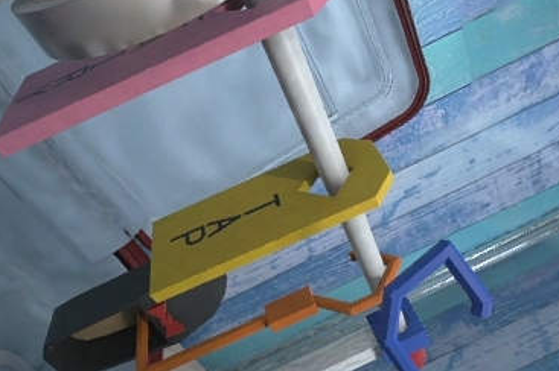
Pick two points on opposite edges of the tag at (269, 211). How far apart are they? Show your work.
True span ≈ 12.9 cm
Opposite edges: (151, 263), (385, 161)
Apparent span = √((385 - 151)² + (263 - 161)²) = 255 px
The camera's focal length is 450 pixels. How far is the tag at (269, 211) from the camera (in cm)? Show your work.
Depth = focal length · true span / apparent span = 450 · 12.9 / 255 = 22.8 cm
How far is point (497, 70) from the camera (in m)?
0.73
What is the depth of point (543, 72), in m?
0.75
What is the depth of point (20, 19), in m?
0.13
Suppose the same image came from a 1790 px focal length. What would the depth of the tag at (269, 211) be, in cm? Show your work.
Depth = focal length · true span / apparent span = 1790 · 12.9 / 255 = 90.6 cm
